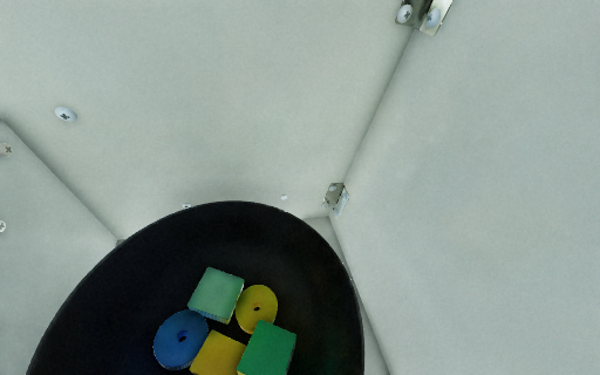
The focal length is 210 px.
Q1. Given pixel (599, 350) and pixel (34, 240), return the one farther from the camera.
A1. Pixel (34, 240) is further.

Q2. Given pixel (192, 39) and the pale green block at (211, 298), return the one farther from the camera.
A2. The pale green block at (211, 298) is further.

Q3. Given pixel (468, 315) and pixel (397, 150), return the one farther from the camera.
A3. Pixel (397, 150) is further.

